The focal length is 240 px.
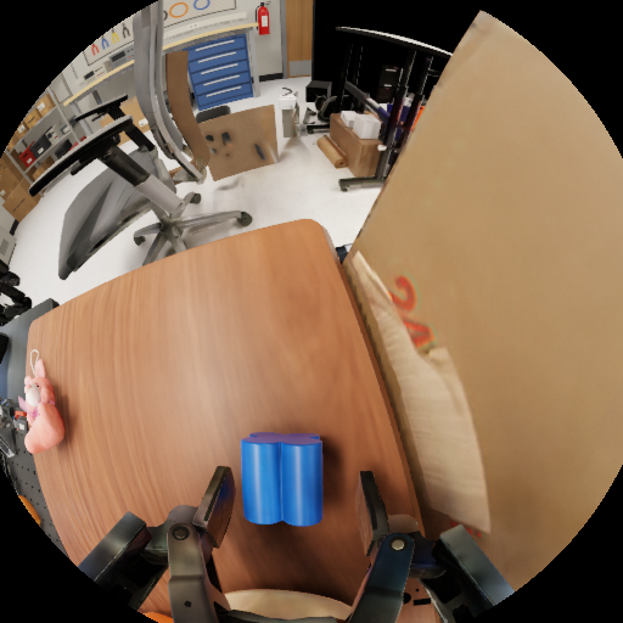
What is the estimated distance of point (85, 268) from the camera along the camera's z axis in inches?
40.19

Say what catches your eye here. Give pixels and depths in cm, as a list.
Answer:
- chair (87, 230): 48.9 cm
- white box (361, 123): 95.7 cm

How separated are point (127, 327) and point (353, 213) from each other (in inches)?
46.09

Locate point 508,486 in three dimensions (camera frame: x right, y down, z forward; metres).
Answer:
(0.098, 0.087, 0.067)

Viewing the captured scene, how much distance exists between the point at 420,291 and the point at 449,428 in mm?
84

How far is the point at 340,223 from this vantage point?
3.628 feet

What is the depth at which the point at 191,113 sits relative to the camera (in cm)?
53.4

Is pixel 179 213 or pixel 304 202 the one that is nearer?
pixel 179 213

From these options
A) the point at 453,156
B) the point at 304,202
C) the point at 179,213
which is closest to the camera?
the point at 453,156

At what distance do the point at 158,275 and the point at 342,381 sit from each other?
0.148 metres

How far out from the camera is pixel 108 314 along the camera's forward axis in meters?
0.139

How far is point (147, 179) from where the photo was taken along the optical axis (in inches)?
16.92

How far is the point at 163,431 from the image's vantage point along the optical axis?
11.4cm

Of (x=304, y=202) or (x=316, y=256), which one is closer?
(x=316, y=256)

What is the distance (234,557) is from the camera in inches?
3.37

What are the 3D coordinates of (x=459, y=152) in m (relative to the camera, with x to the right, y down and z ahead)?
(0.064, -0.069, 0.074)

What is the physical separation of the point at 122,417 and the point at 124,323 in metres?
0.068

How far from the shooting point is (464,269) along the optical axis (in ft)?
0.302
